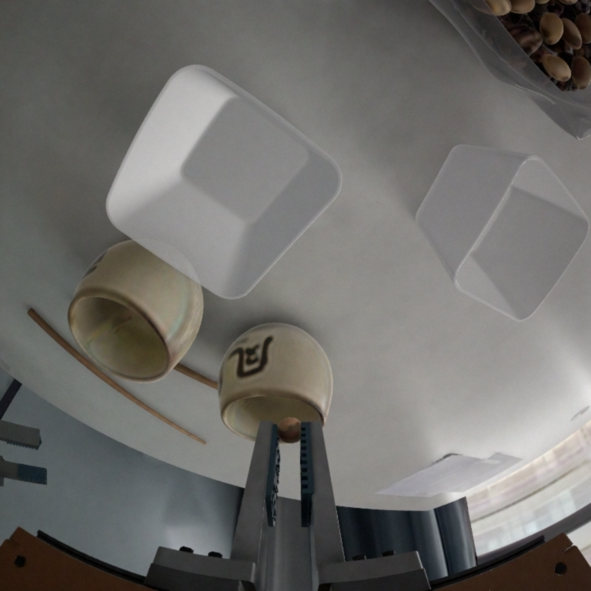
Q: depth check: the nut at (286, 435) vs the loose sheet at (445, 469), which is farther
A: The loose sheet is the farther one.
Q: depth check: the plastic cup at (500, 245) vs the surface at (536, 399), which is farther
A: The surface at (536, 399) is the farther one.
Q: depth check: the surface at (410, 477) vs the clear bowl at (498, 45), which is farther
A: The surface at (410, 477) is the farther one.
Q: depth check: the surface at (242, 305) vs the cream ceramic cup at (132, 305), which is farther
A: The surface at (242, 305) is the farther one.
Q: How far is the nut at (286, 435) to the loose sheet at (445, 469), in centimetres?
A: Close to 46.1 centimetres.
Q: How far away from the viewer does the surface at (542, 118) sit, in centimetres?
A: Its depth is about 10.6 centimetres.
